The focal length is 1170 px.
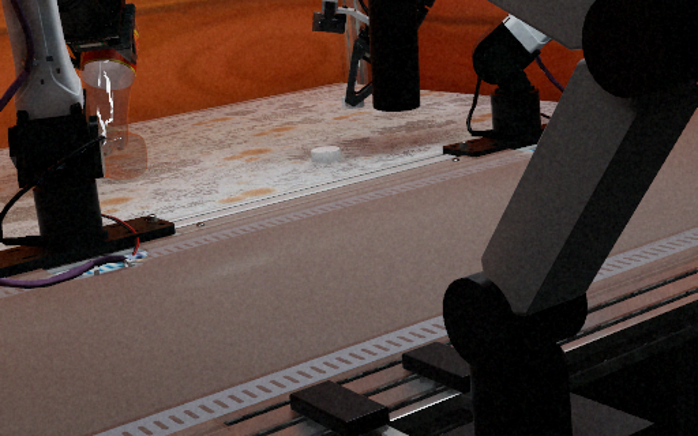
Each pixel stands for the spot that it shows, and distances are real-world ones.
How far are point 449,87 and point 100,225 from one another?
105.4 centimetres

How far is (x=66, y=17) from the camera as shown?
137.4 cm

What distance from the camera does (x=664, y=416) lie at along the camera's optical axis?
69.86 inches

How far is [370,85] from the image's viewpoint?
148.0 centimetres

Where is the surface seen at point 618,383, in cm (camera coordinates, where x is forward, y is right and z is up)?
(261.5, 60.3, -37.1)

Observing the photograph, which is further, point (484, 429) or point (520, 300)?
point (484, 429)

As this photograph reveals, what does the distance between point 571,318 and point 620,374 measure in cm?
212.4

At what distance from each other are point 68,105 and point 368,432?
563mm

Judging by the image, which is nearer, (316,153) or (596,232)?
(596,232)

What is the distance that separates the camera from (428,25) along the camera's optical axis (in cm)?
210.6

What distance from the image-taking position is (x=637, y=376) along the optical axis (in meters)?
2.641

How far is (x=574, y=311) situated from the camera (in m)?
0.623

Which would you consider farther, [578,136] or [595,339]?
[595,339]

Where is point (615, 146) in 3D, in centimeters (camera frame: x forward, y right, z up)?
(51.5, 11.8, 3.2)

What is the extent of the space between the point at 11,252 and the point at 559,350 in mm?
690

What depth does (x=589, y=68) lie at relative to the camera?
51.0cm

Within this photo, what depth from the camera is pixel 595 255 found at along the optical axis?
1.921 ft
